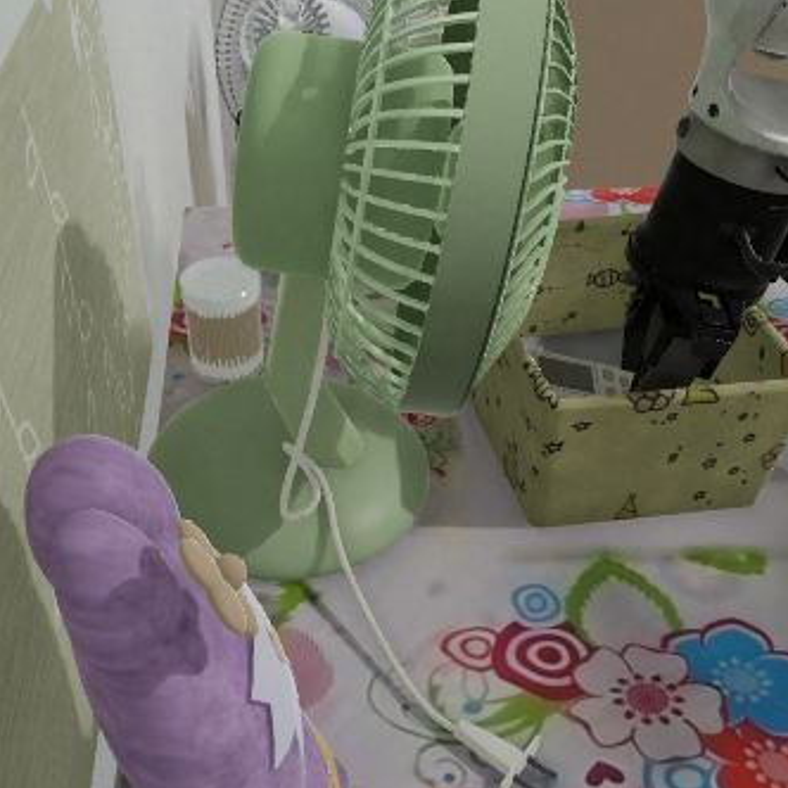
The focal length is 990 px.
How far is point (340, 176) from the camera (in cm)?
42.5
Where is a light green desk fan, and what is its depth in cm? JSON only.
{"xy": [466, 238], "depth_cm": 37.5}
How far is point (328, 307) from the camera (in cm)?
45.6
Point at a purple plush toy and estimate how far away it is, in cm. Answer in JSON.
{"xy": [205, 701], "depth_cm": 31.9}
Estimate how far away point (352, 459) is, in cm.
60.5
